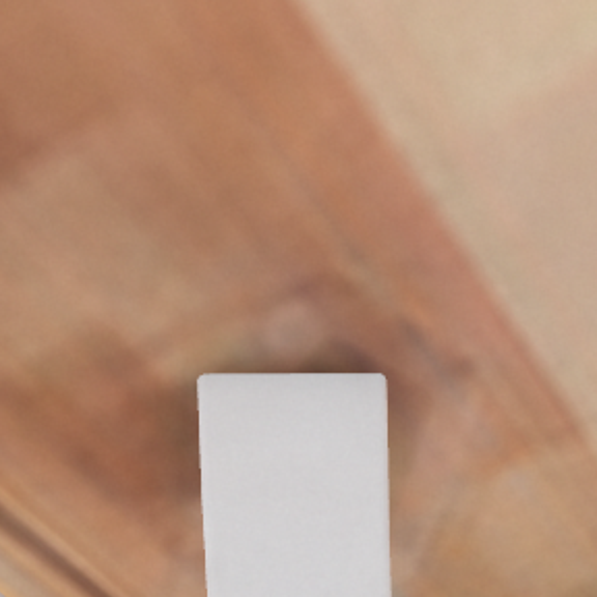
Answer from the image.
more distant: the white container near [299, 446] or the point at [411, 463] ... point at [411, 463]
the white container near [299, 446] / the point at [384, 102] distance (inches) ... 2.3
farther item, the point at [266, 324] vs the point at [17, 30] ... point at [266, 324]
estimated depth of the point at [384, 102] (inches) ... 6.6
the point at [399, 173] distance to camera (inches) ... 6.9
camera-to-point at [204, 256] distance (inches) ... 7.2
